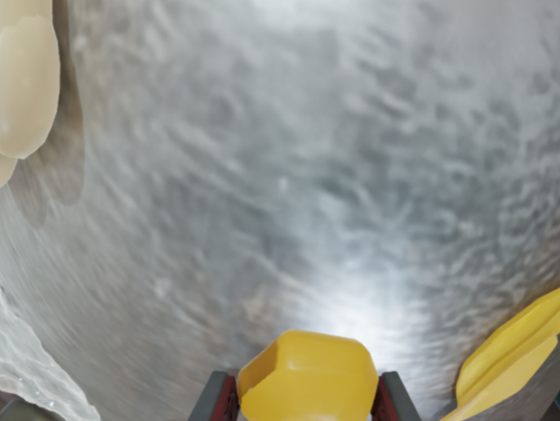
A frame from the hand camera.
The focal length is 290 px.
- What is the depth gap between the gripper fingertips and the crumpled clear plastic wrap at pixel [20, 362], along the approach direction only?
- 0.6 cm in the pointing direction.
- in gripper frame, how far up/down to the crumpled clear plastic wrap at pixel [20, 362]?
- It's 2.9 cm down.
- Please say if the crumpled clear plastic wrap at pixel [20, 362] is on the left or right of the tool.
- Going by the photo, left.
